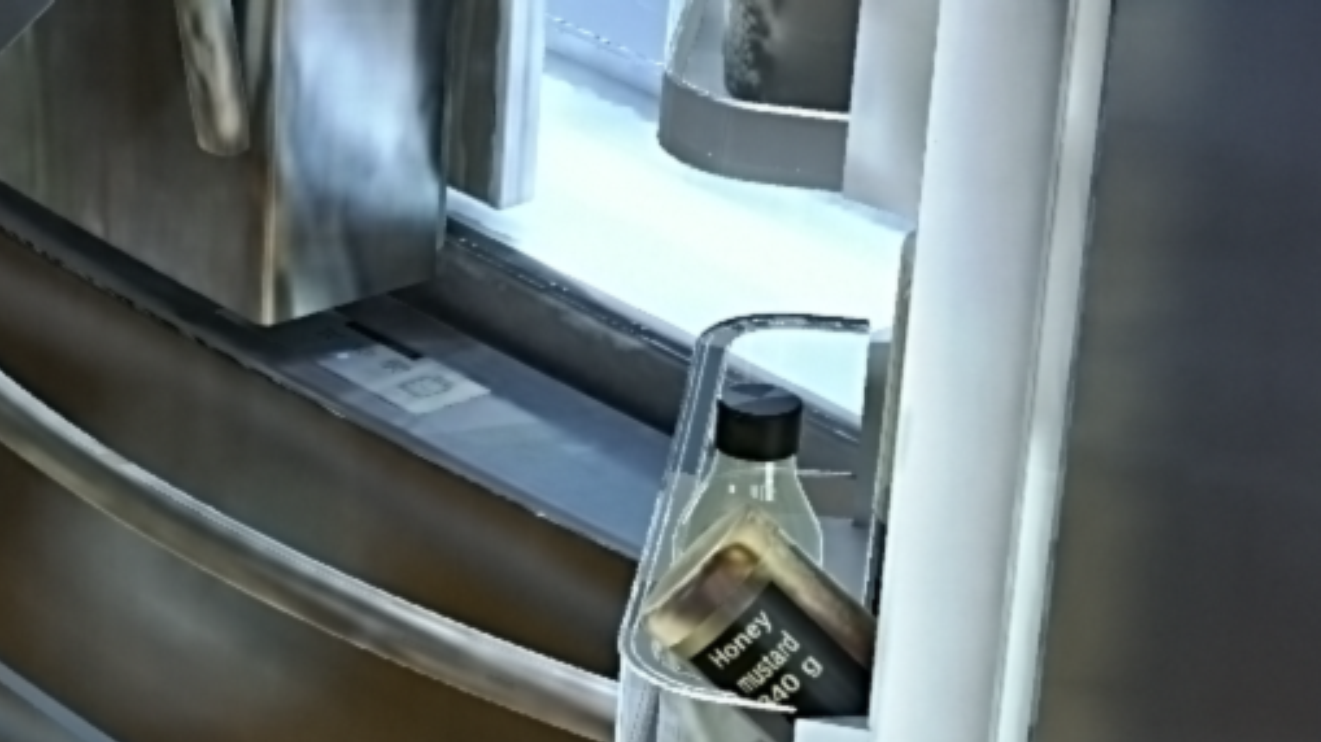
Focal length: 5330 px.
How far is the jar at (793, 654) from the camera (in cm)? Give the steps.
Real span ≈ 6.0 cm
Opposite edges: (730, 594), (858, 715)
Span in pixels = √((858 − 730)² + (715 − 594)²) = 176 px
Distance from the camera = focal length × real span / span in pixels = 5330 × 6.0 / 176 = 181.7 cm
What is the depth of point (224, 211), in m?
2.432
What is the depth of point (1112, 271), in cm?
163.2
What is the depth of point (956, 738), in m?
1.758
